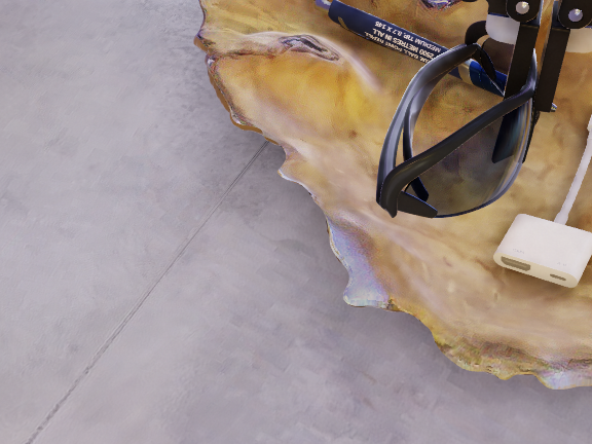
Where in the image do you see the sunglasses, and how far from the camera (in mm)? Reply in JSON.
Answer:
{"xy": [459, 180], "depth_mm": 283}

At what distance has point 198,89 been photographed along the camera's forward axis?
44.6 cm

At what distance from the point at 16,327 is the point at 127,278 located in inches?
2.05

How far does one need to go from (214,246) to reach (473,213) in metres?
0.124

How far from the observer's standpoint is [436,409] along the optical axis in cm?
32.0

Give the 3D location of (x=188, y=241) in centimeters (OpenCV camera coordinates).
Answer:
(-5.1, 0.9, 38.0)

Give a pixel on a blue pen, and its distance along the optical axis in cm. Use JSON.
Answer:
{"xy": [397, 43], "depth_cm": 42.0}

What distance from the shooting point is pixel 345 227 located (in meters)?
0.324

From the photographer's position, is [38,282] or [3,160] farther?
[3,160]

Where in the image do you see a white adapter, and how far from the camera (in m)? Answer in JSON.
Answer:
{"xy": [547, 238], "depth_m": 0.337}

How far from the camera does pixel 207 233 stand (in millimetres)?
382

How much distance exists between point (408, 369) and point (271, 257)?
8.5cm

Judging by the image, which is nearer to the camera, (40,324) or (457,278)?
(457,278)

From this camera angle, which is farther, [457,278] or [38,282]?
[38,282]

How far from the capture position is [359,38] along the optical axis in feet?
1.433

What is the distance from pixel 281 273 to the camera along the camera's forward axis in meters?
0.366

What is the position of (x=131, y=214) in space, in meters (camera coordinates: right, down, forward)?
(-0.081, -0.004, 0.392)

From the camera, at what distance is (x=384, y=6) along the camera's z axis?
0.444m

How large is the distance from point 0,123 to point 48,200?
6.7 cm

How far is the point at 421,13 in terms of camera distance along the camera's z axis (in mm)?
441
